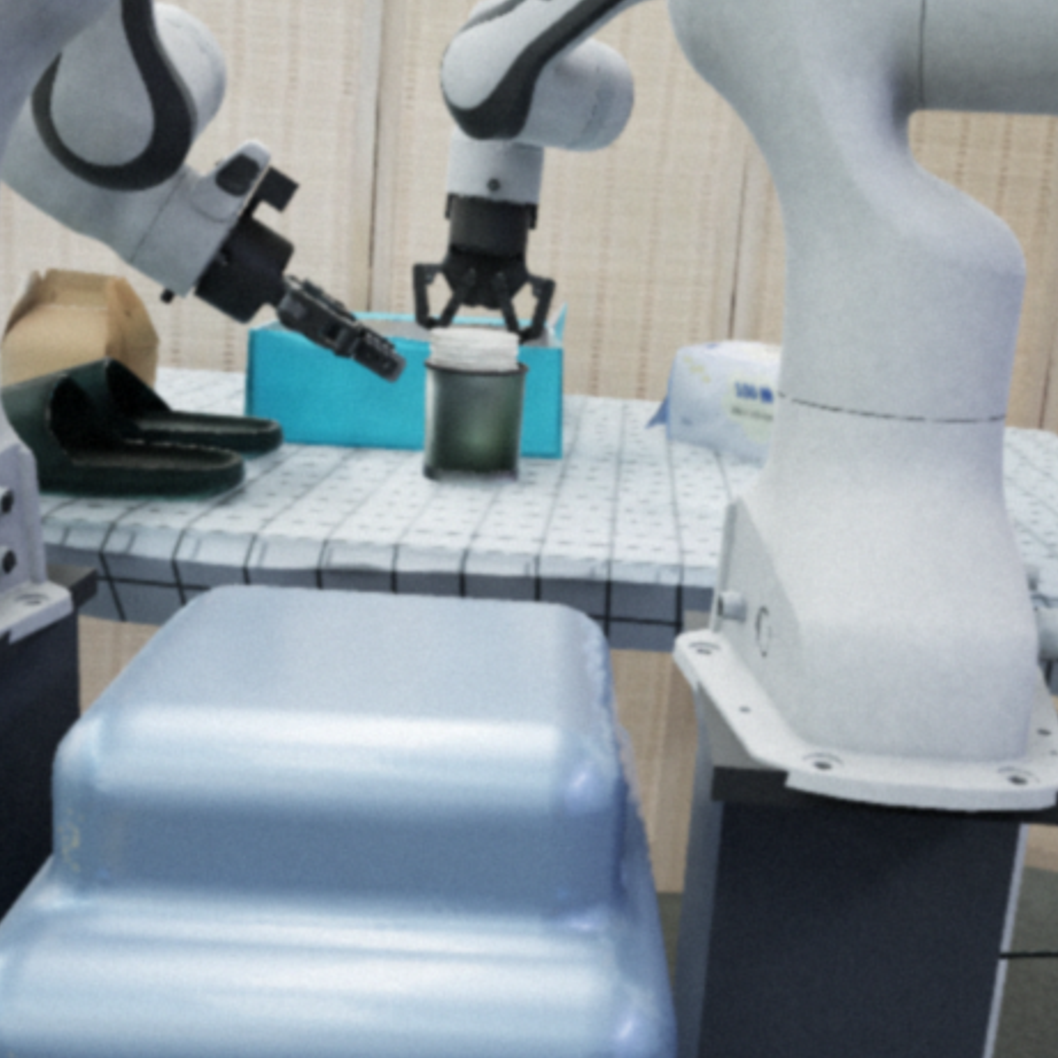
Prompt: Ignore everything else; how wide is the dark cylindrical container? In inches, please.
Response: Around 3.1 inches.

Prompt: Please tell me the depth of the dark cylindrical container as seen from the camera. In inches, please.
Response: Around 40.7 inches.

